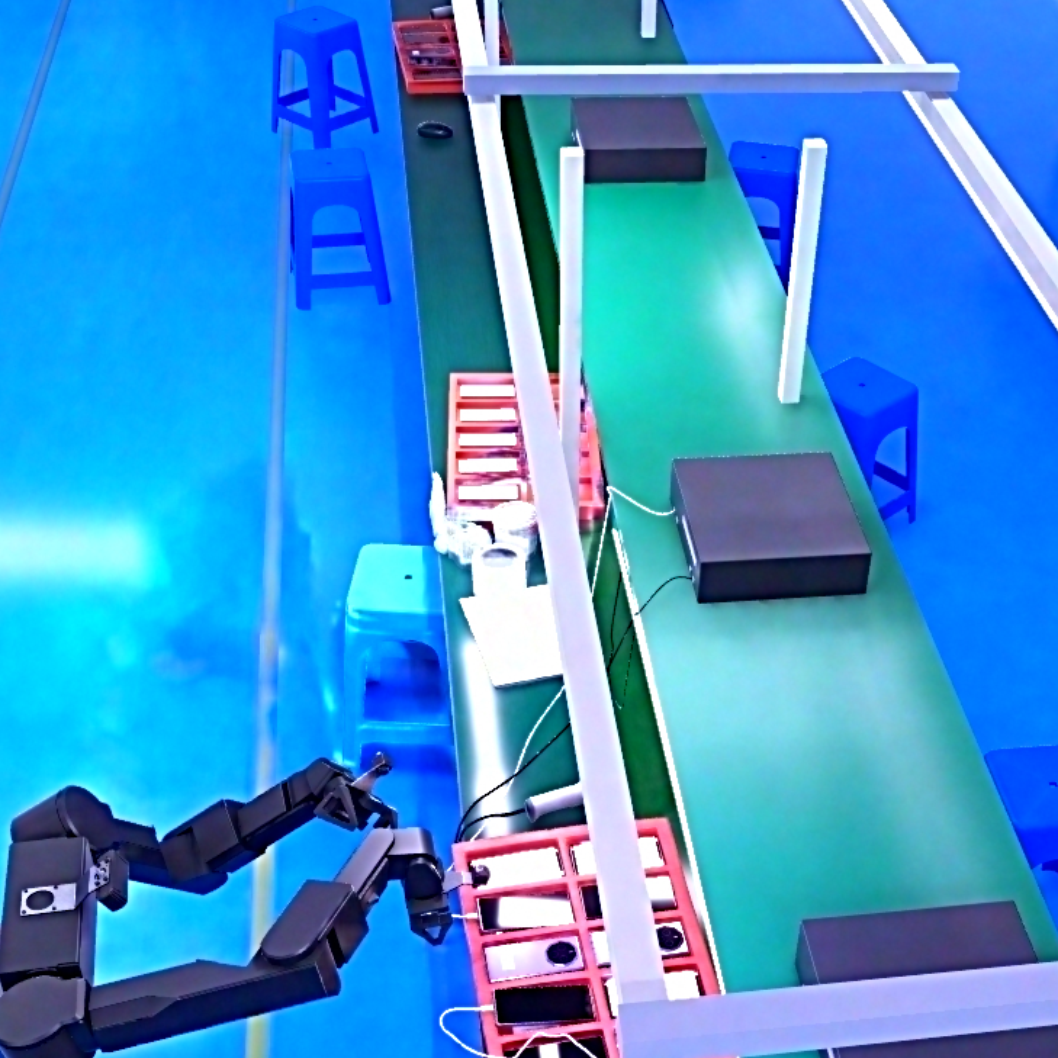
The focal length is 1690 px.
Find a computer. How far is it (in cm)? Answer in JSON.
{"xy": [806, 520], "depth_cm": 297.1}
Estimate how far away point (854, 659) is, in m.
2.829
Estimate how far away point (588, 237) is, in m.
3.944
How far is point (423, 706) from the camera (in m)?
4.504
